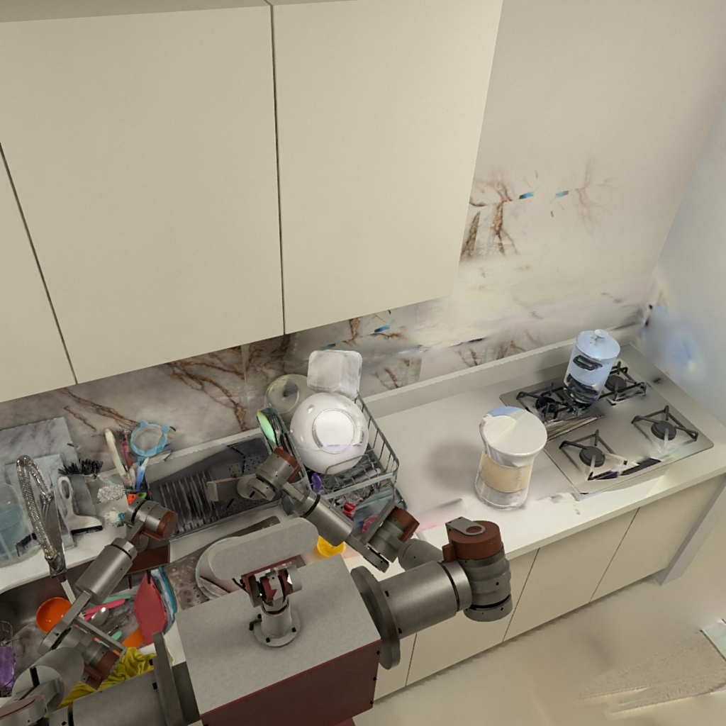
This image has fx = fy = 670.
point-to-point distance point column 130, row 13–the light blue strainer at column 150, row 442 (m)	1.2
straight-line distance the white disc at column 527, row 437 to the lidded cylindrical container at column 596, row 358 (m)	0.5
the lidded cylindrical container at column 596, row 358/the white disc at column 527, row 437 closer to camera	white disc
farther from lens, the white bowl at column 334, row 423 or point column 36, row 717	white bowl at column 334, row 423
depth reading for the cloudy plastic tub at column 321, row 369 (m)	1.9
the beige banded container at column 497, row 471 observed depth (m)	2.0
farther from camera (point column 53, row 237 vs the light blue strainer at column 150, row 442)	light blue strainer at column 150, row 442
